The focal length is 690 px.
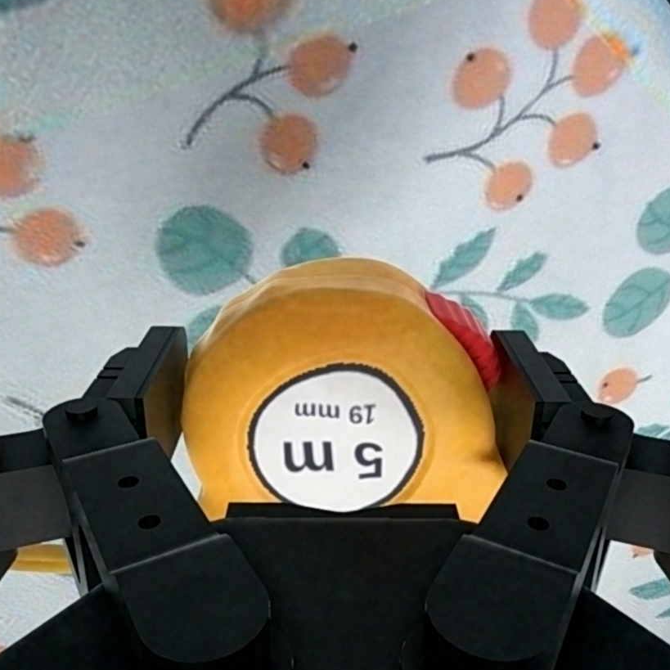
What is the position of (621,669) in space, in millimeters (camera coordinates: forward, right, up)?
(68, 28, -33)

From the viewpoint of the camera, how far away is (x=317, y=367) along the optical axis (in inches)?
5.18

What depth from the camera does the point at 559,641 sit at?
2.60 inches

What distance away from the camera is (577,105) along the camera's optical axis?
0.25 metres

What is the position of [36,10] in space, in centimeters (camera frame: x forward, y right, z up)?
(20.7, -8.9, 9.7)

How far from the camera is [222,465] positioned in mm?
140

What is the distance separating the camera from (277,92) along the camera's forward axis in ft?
0.76

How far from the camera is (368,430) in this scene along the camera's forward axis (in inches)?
5.40

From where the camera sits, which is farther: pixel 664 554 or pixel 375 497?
pixel 375 497

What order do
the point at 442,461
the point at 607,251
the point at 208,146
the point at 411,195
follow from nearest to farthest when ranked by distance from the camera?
the point at 442,461
the point at 208,146
the point at 411,195
the point at 607,251

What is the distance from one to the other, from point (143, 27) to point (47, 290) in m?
0.10

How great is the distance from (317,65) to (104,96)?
0.07m

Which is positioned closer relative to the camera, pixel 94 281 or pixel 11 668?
pixel 11 668

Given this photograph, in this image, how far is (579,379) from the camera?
321mm

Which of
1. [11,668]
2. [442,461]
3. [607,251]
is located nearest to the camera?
[11,668]

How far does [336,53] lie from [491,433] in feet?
0.48

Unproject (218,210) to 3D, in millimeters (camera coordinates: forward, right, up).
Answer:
(249, -42, 45)

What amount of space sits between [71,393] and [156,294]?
0.181ft

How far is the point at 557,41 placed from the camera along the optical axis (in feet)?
0.79

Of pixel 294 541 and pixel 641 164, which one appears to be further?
pixel 641 164

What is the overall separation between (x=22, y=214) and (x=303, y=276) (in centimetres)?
14.1

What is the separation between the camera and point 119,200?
240mm

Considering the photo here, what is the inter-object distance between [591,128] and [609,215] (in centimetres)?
3.9
